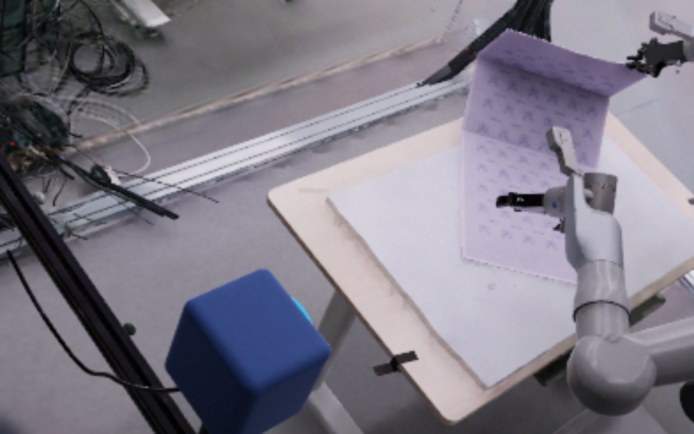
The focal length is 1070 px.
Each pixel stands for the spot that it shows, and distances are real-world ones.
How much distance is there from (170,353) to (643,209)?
5.115ft

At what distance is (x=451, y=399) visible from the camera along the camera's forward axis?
1981 millimetres

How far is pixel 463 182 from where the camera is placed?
7.619 feet

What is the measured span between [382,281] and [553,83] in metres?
0.715

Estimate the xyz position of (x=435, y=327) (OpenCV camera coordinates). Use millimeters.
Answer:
(170, 211, 2054)

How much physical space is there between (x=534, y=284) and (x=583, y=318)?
595 mm

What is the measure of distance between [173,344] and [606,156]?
1.621m

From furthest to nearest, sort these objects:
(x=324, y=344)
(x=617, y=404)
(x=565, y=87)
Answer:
1. (x=565, y=87)
2. (x=617, y=404)
3. (x=324, y=344)

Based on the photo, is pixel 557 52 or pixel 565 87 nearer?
pixel 557 52

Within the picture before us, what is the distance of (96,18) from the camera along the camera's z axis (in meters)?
3.245

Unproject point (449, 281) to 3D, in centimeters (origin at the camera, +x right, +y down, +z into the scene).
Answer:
(20.5, 12.9, 213.6)

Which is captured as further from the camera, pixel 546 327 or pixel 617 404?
pixel 546 327

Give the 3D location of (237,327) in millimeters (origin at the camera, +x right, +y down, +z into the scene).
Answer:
(-109, 111, 1109)

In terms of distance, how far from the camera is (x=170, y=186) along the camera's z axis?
9.383ft

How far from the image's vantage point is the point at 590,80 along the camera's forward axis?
245.2cm

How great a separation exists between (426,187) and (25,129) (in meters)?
1.181

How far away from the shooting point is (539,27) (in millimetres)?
3476

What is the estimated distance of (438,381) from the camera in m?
1.998

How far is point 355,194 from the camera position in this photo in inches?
87.29

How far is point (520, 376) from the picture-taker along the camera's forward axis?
6.755 feet

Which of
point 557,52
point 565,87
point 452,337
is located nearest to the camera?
point 452,337

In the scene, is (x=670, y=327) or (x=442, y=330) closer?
(x=670, y=327)

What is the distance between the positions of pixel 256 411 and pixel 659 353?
713 mm
